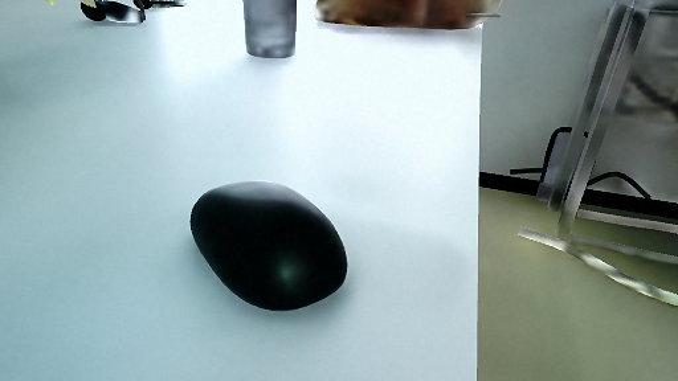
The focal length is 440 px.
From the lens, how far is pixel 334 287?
0.669 ft

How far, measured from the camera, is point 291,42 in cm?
62.2

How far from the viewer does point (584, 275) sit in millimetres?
1388

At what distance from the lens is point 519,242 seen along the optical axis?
1.530m

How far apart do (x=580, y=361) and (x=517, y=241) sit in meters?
0.507

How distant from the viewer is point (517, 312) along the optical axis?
1234 millimetres

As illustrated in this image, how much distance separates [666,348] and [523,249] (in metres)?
0.469

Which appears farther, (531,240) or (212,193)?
(531,240)

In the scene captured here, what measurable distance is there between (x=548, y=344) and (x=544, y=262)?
366 millimetres

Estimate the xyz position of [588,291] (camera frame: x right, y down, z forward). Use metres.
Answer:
(0.757, 0.307, 1.324)

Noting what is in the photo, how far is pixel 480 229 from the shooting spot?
1591 millimetres

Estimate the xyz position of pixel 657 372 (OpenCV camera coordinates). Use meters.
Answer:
(0.786, 0.449, 1.078)

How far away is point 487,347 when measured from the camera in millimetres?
1123

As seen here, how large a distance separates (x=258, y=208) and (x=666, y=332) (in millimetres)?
1408

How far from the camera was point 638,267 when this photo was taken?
143.6 centimetres

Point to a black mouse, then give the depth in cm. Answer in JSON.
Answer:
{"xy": [281, 269], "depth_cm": 19.2}

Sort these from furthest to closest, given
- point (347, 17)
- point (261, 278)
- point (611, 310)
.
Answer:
point (611, 310) > point (347, 17) > point (261, 278)

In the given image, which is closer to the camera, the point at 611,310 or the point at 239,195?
the point at 239,195
